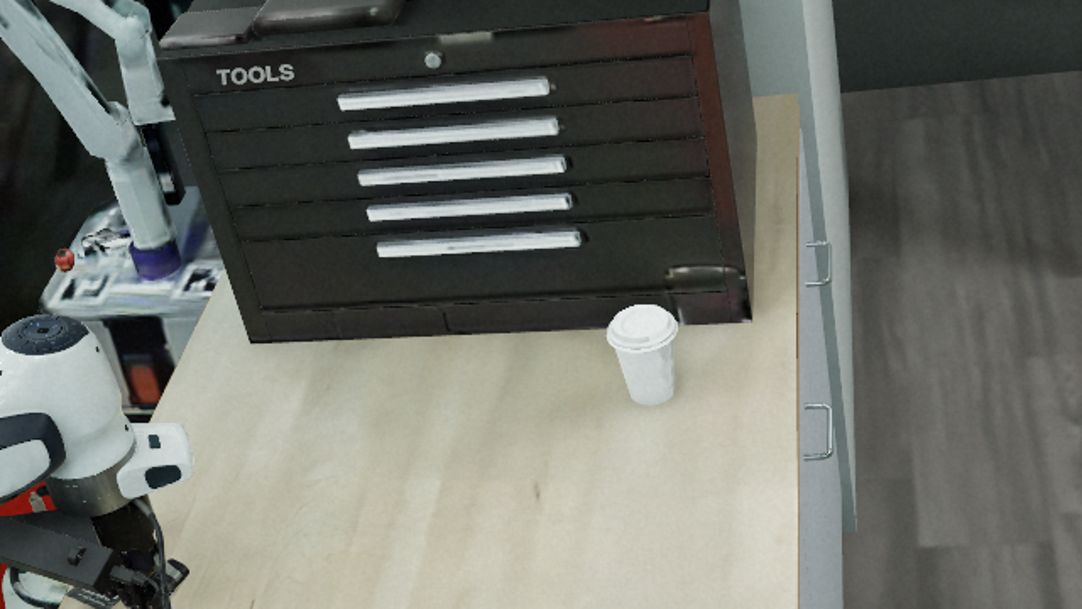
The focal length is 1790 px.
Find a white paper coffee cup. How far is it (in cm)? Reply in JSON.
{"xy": [656, 364], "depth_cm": 205.0}
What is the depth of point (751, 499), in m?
1.920
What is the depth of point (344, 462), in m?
2.101
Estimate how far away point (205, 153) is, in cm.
218.4
